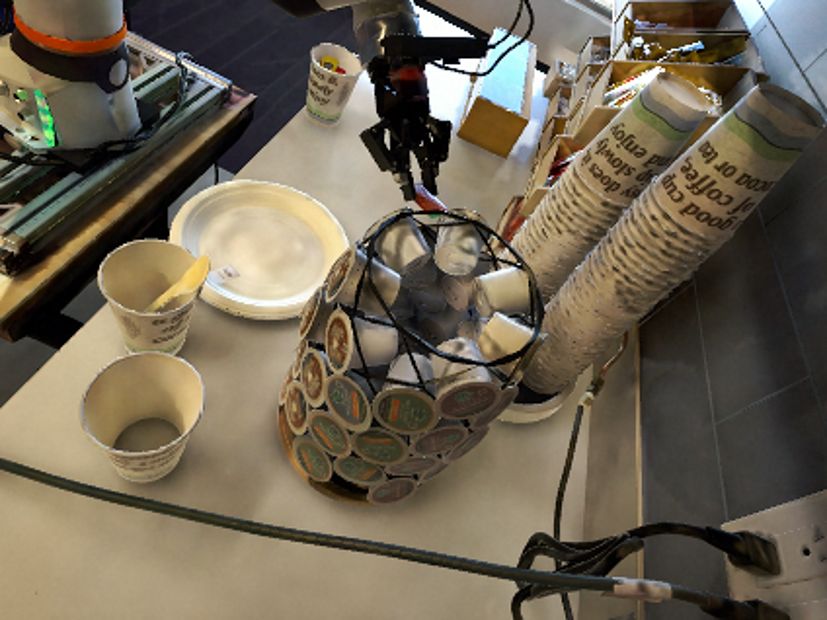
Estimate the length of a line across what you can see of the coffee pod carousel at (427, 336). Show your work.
True size ~ 30.9 cm
Edges: (328, 497), (493, 231)
Size in the image = sqrt((493 - 328)**2 + (497 - 231)**2) = 313 px
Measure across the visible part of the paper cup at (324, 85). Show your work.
True size ~ 13.2 cm
Edges: (308, 119), (343, 48)
Size in the image = sqrt((343 - 308)**2 + (119 - 48)**2) = 79 px
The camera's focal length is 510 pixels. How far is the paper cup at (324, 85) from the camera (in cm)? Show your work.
Depth = focal length * true size / size in the image = 510 * 13.2 / 79 = 85.2 cm
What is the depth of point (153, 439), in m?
0.490
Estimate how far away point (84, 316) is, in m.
1.413
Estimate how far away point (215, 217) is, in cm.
68.6
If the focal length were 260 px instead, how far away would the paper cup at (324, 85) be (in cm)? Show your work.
Depth = focal length * true size / size in the image = 260 * 13.2 / 79 = 43.4 cm
